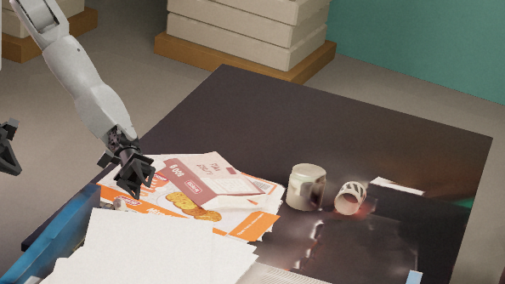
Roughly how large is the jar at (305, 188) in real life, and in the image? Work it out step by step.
Physical size ≈ 15.7 cm
Opposite edges: (302, 210), (310, 164)
Apparent size = √((310 - 302)² + (210 - 164)²) = 47 px
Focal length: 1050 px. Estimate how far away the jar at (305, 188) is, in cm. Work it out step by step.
Distance from the camera = focal length × physical size / apparent size = 1050 × 15.7 / 47 = 350.7 cm
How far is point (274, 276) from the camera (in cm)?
270.2
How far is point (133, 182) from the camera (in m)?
2.841
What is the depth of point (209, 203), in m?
3.029
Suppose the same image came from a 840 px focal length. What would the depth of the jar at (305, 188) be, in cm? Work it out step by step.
Distance from the camera = focal length × physical size / apparent size = 840 × 15.7 / 47 = 280.6 cm
